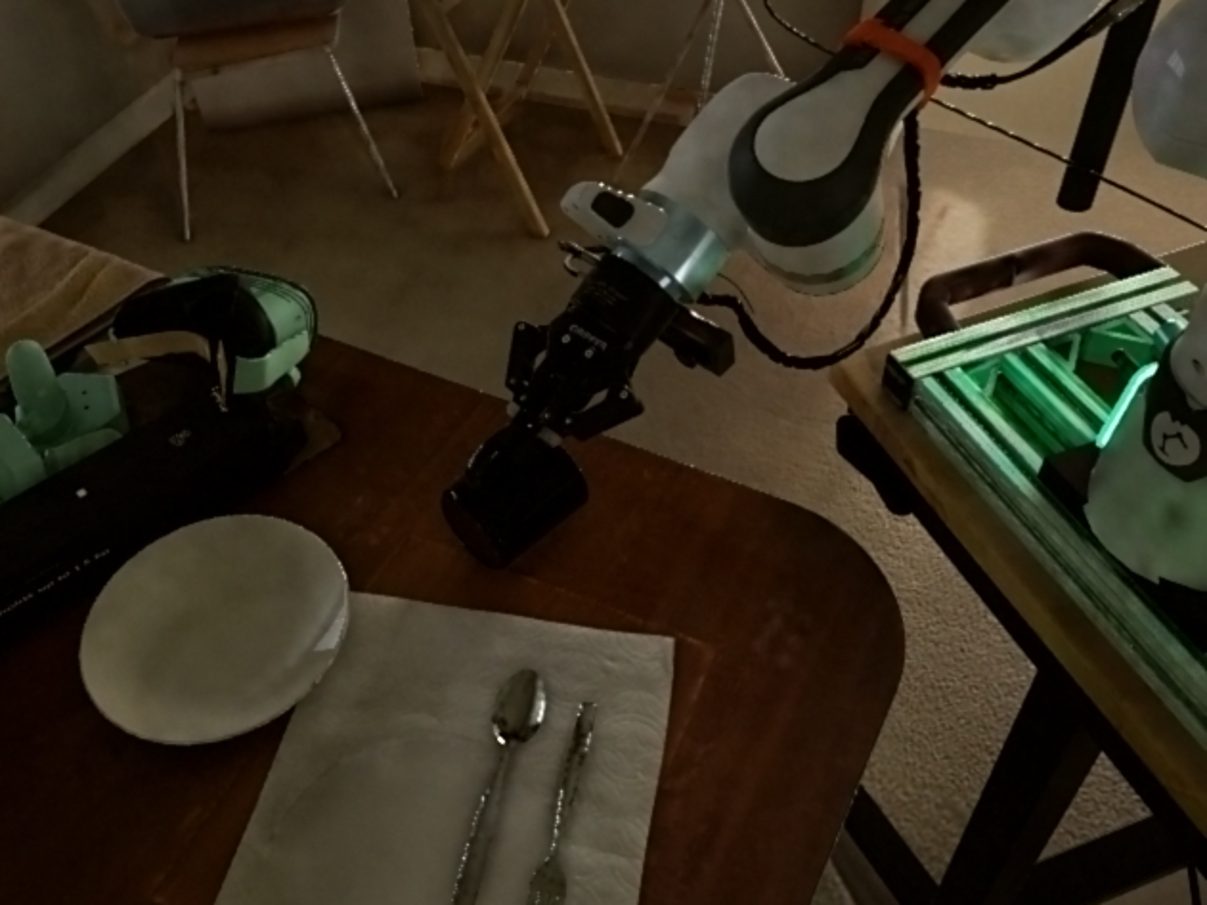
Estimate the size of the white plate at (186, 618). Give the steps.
Physical size: about 21.9 cm
Edges: (88, 693), (341, 566)
Apparent size = sqrt((341 - 88)^2 + (693 - 566)^2) = 283 px
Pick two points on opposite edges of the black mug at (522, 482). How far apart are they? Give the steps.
Physical size: about 11.8 cm
Edges: (457, 536), (563, 449)
Apparent size = sqrt((563 - 457)^2 + (536 - 449)^2) = 137 px
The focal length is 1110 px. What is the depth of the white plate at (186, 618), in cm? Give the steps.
Distance = focal length * physical size / apparent size = 1110 * 21.9 / 283 = 85.9 cm
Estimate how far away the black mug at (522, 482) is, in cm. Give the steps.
Distance = focal length * physical size / apparent size = 1110 * 11.8 / 137 = 95.6 cm
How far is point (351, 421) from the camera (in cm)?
108.6
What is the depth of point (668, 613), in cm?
89.3
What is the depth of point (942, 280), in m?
1.01
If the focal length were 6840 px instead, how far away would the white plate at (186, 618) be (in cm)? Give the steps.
Distance = focal length * physical size / apparent size = 6840 * 21.9 / 283 = 529.3 cm
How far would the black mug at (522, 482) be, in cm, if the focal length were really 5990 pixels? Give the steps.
Distance = focal length * physical size / apparent size = 5990 * 11.8 / 137 = 515.9 cm
